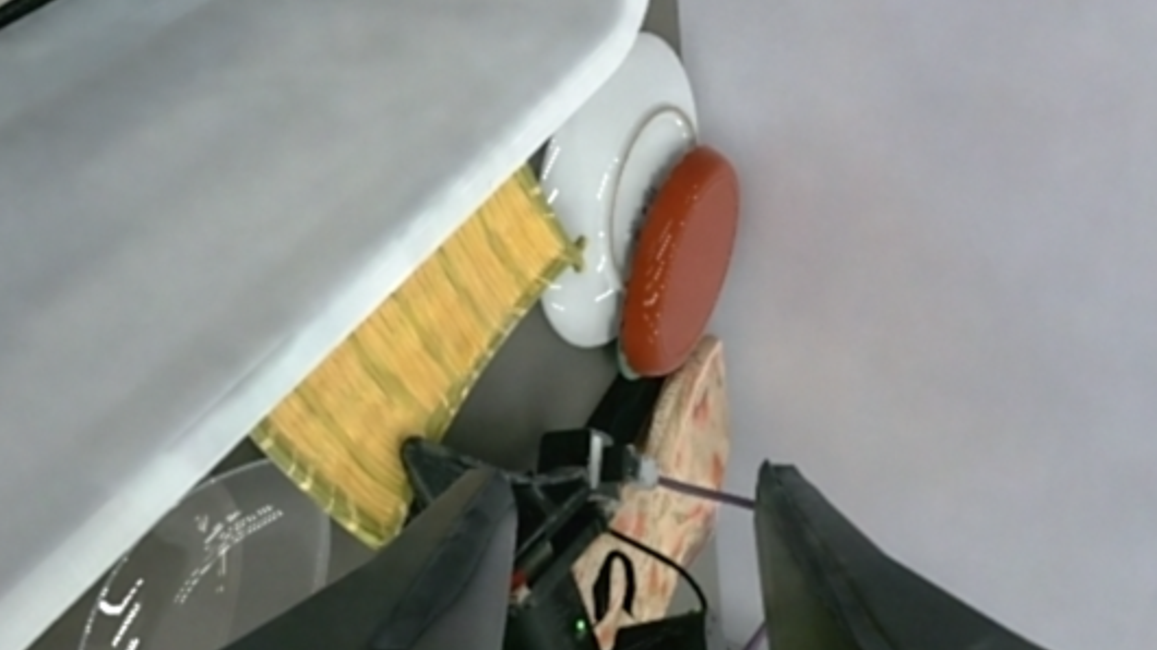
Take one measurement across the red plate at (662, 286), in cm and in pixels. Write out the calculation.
True span ≈ 16.3 cm
Edges: (646, 374), (715, 150)
Span in the image = √((715 − 646)² + (374 − 150)²) = 234 px
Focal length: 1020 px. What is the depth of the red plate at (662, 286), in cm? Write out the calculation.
Depth = focal length × true span / span in the image = 1020 × 16.3 / 234 = 71.1 cm
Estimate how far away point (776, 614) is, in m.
0.129
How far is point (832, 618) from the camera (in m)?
0.094
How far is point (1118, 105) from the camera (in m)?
0.617
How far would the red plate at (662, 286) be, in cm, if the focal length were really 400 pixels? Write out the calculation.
Depth = focal length × true span / span in the image = 400 × 16.3 / 234 = 27.9 cm
